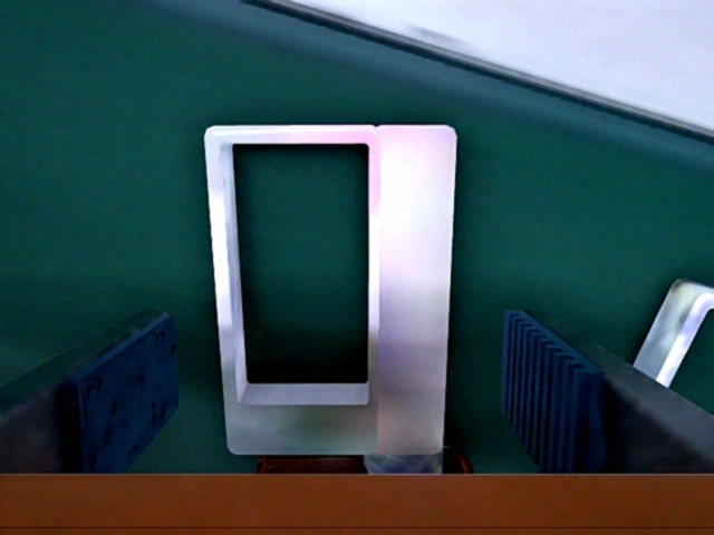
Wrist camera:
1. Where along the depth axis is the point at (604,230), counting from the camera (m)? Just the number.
0.140
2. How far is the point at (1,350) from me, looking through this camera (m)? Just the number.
0.152
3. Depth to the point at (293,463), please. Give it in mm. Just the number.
158
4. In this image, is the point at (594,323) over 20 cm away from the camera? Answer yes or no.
no
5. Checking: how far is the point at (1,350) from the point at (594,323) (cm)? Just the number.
17.1
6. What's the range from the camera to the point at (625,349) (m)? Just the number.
0.151
